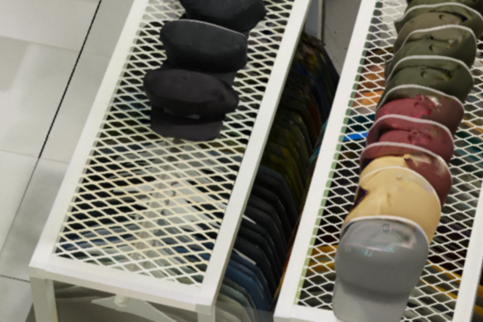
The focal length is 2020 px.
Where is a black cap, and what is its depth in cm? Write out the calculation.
Location: (175, 93)
Endpoints: (148, 99), (231, 112)
Span in the image = √((231 - 148)² + (112 - 99)²) = 84 px
Physical span ≈ 18.5 cm
Depth = focal length · physical span / span in the image = 2020 · 18.5 / 84 = 444.9 cm
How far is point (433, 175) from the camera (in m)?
4.252
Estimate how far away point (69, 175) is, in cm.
435.5
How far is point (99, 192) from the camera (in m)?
4.628
